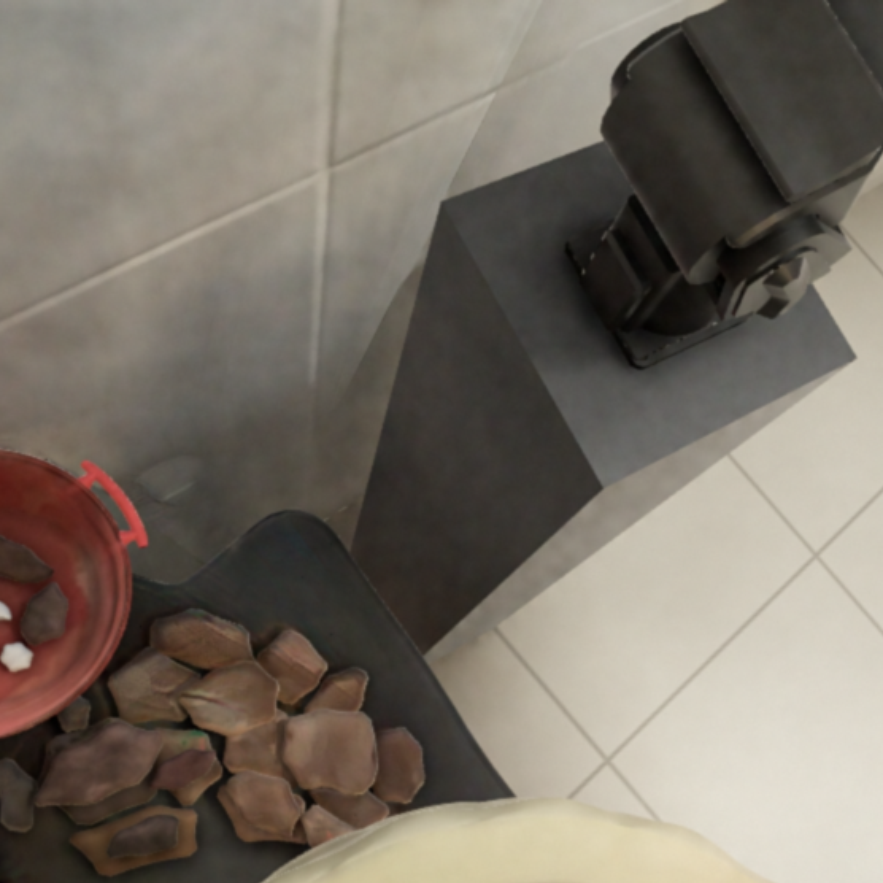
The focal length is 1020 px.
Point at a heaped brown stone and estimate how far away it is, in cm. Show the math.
Position in the image: (308, 667)
Opposite edges: (270, 643), (310, 690)
Size in pixels = √((310 − 270)² + (690 − 643)²) = 62 px
Physical size ≈ 3.3 cm
Depth = focal length × physical size / size in pixels = 1020 × 3.3 / 62 = 54.3 cm
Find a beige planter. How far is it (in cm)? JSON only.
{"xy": [491, 850], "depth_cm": 27.3}
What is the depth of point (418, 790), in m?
0.55
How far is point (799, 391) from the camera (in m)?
0.47
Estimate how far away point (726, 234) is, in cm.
31.4
